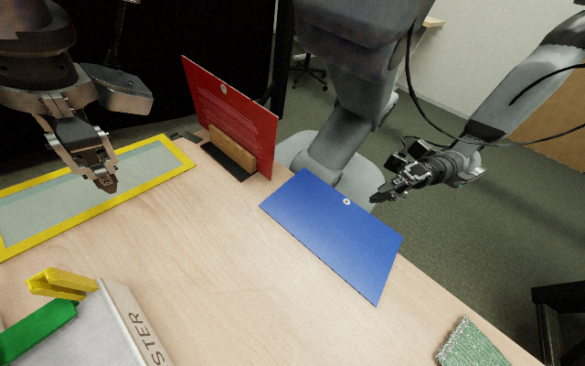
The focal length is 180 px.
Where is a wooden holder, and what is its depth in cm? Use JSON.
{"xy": [244, 161], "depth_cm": 34.8}
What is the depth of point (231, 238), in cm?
28.1
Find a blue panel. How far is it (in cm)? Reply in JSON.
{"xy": [369, 242], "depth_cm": 31.2}
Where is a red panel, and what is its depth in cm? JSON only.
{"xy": [224, 100], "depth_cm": 30.4}
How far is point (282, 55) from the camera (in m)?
1.125
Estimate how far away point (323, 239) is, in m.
0.302
